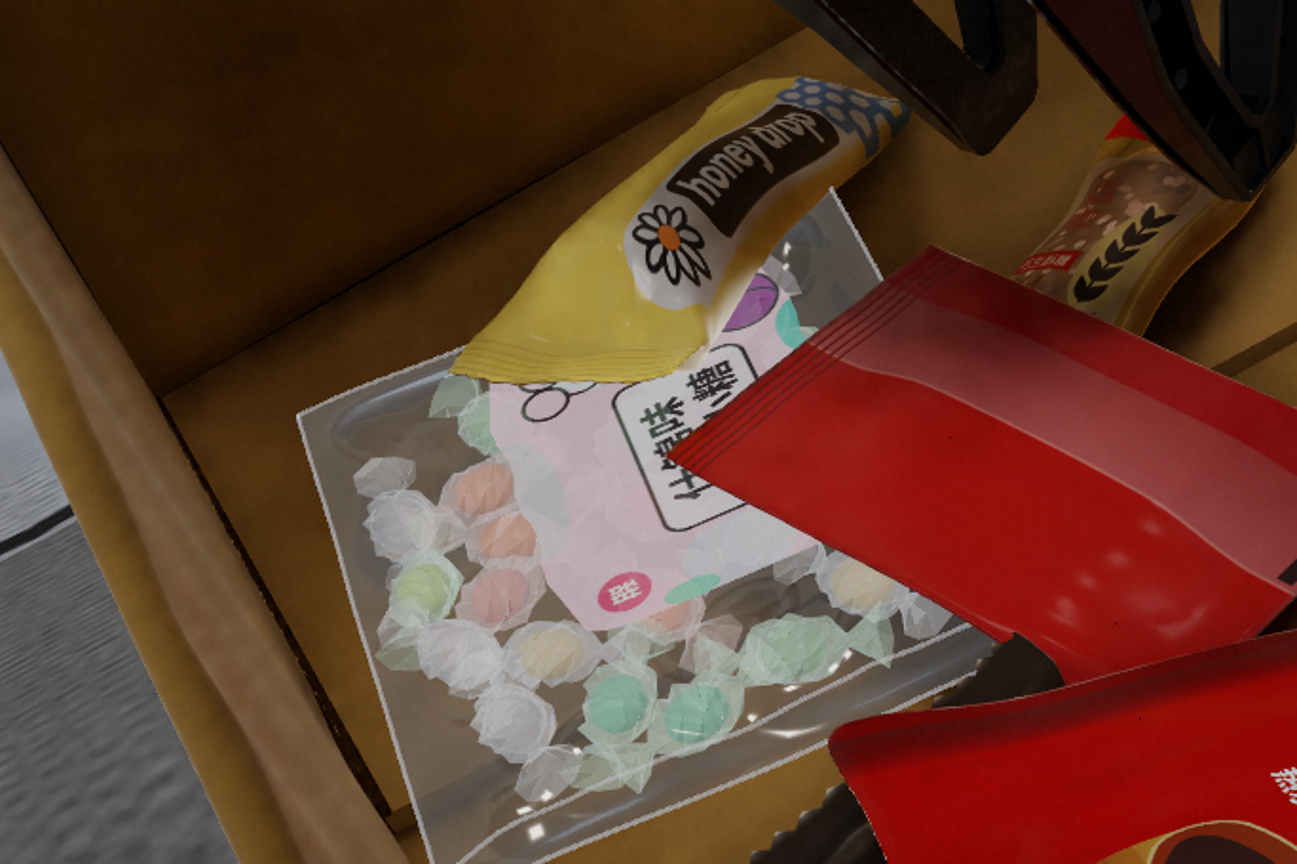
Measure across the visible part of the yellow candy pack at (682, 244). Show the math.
Real size ≈ 2.4 cm
Endpoints: (615, 186), (742, 295)
Size in pixels = √((742 - 615)² + (295 - 186)²) = 167 px
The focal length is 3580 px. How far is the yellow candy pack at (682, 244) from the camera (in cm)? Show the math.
Distance from the camera = focal length × real size / size in pixels = 3580 × 2.4 / 167 = 51.4 cm
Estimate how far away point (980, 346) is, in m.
0.48
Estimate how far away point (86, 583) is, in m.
0.60
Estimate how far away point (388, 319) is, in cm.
57.4
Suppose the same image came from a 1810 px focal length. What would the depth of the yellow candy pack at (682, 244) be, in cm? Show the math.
Distance from the camera = focal length × real size / size in pixels = 1810 × 2.4 / 167 = 26.0 cm
